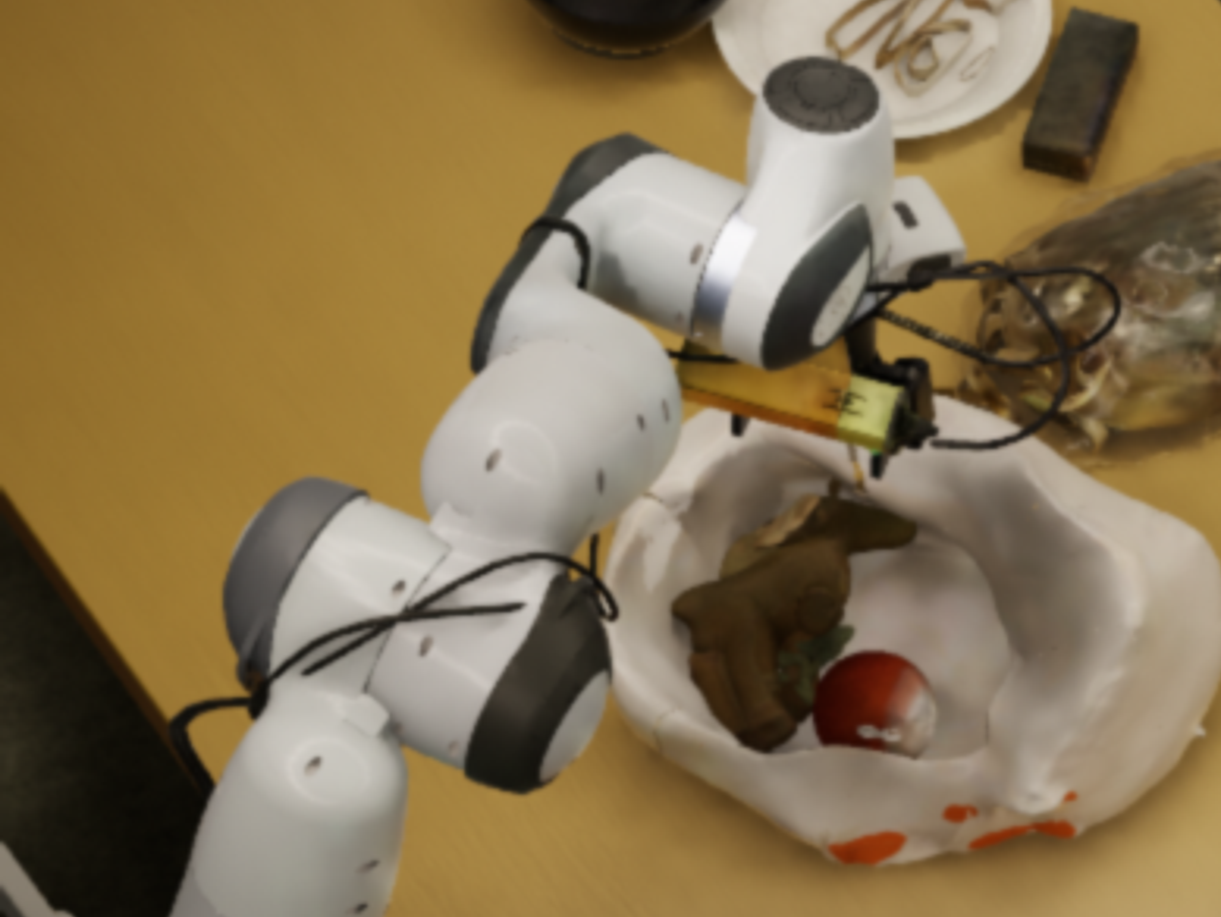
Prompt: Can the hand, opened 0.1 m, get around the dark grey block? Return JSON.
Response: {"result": true}

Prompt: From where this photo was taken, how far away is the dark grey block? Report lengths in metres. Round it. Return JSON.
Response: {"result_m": 4.7}

